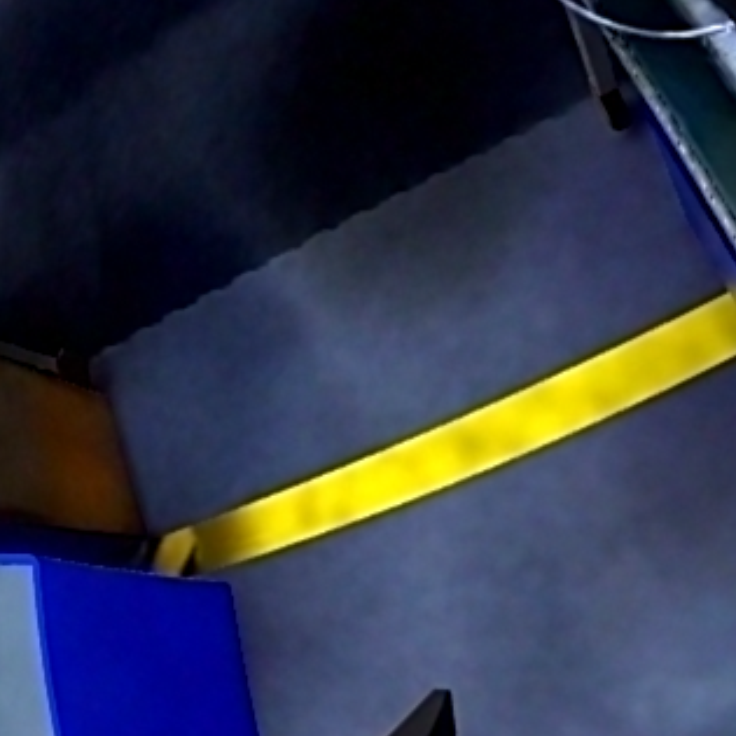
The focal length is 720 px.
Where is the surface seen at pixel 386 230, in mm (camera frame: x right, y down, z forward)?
(22, -167, 873)

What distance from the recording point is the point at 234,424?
93.3 cm

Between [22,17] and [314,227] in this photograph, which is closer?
[314,227]

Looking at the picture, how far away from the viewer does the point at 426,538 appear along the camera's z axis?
2.603 feet

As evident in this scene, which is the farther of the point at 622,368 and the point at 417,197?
the point at 417,197

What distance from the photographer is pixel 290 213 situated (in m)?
0.94

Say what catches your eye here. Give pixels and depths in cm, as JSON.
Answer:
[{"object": "blue box", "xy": [134, 643], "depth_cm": 72.9}]

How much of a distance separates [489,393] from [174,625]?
0.45 meters

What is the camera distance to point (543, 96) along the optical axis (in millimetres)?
804

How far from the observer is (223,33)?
1.08 m

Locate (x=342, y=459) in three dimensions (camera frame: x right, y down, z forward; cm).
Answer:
(-3.2, 10.7, 85.4)

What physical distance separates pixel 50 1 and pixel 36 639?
1326 millimetres

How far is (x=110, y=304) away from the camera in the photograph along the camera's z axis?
107.8 centimetres

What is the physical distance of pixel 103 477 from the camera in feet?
3.12

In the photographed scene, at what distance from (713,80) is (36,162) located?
4.051ft

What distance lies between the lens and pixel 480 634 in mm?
751

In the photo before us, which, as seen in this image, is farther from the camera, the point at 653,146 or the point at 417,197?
the point at 417,197

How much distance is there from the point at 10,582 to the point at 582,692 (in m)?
0.58
